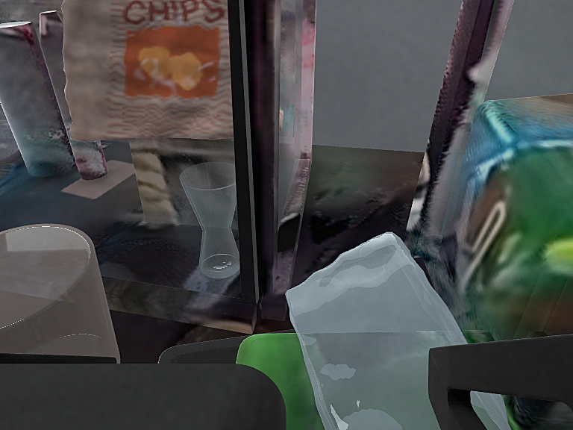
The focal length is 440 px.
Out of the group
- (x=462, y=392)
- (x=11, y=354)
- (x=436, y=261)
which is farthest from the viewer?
(x=436, y=261)

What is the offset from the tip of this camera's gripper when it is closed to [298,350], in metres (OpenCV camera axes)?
(0.010, 0.024, 0.103)

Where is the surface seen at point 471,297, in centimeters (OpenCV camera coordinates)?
(11.2, 5.0, 26.4)

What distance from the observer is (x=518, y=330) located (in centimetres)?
21.6

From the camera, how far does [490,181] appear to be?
0.805ft

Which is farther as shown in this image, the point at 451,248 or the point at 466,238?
the point at 451,248

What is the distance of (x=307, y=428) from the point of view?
7.57 inches

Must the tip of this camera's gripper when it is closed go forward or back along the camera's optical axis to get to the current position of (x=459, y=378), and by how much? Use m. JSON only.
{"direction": "back", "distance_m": 0.023}

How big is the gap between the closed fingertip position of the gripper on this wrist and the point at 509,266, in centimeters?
15.2

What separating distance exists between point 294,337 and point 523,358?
0.167 m

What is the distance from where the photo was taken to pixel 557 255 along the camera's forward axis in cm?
19.0

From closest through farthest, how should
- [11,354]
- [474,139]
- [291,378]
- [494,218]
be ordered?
[11,354], [291,378], [494,218], [474,139]

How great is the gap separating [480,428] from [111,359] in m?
0.096

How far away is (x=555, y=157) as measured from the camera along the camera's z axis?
20.0 centimetres

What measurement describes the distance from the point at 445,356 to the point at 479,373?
17 mm

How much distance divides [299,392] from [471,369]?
127 mm

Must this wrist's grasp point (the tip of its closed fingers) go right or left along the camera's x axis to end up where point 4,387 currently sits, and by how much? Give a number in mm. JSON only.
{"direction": "left", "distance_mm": 26}

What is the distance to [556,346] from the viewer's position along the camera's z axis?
0.226ft

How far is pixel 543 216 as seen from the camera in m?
0.192

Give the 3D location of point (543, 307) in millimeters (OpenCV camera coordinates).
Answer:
(120, 43, 204)

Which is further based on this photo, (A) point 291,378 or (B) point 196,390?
(A) point 291,378

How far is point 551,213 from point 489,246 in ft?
0.199

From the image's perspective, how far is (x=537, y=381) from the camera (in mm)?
74

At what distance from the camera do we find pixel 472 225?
0.878ft

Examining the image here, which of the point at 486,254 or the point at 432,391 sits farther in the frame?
the point at 486,254

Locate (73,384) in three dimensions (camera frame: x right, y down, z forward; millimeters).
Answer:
(-23, 18, 47)
